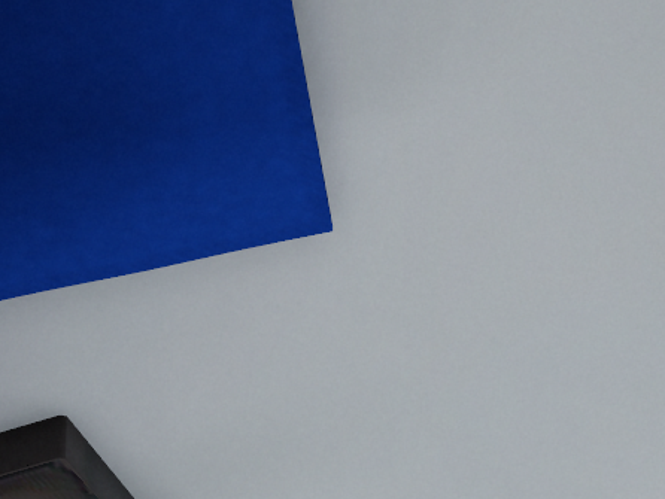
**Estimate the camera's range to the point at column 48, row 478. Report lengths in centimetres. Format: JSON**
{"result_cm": 24.5}

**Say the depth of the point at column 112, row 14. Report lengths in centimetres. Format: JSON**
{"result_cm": 17.0}

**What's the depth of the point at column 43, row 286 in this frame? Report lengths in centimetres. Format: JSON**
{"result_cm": 21.1}

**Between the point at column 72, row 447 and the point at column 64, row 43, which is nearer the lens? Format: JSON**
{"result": "point at column 64, row 43"}

